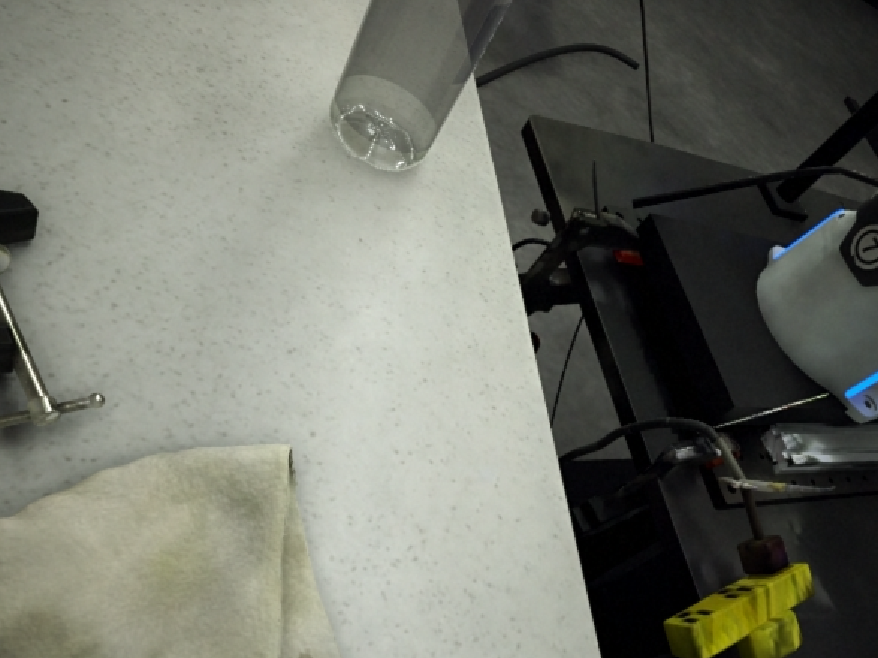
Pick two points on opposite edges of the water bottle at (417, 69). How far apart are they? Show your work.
Actual size ≈ 6.9 cm
Edge pixels: (356, 36), (460, 93)
Apparent size = √((460 − 356)² + (93 − 36)²) = 119 px
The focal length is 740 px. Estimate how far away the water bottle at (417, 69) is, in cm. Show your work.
Depth = focal length × actual size ÷ apparent size = 740 × 6.9 ÷ 119 = 42.9 cm
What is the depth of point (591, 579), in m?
1.149
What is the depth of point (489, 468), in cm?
41.1
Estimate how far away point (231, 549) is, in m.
0.305
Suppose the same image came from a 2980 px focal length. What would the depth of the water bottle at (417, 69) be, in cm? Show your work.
Depth = focal length × actual size ÷ apparent size = 2980 × 6.9 ÷ 119 = 172.8 cm
